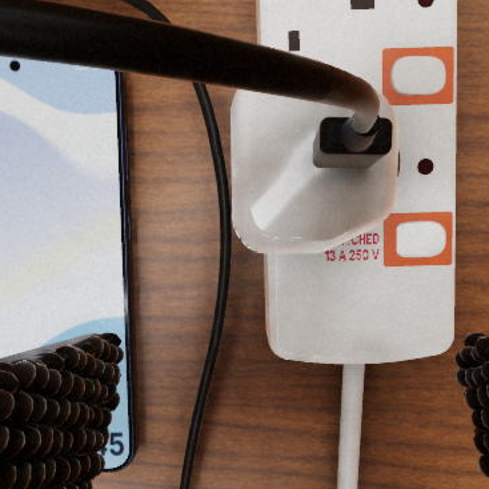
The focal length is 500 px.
Tell me how much farther the gripper must advance to line up with the black charging cable plug located at (352, 147).
[A] 0.8 inches [B] 0.6 inches [C] 0.4 inches [D] 1.2 inches
Answer:
D
How much left-right adjustment before the fingers are lined up with pixel (448, 393)?
[A] left 2.7 inches [B] right 2.7 inches
Answer:
B
In this wrist-cam shot, should you move up or down to point straight at the black charging cable plug located at (352, 147)?
[A] down [B] up
Answer:
B
Must the end effector translate rightward to align with the black charging cable plug located at (352, 147)?
[A] Yes [B] No
Answer:
A
Does pixel (181, 419) appear on the right-hand side relative to the gripper?
[A] No [B] Yes
Answer:
A
What is the depth value of pixel (181, 419)?
[A] 5.4 inches [B] 7.9 inches
Answer:
B
how about pixel (448, 393), up or down from the gripper's centerline in the gripper cam?
[A] down [B] up
Answer:
A
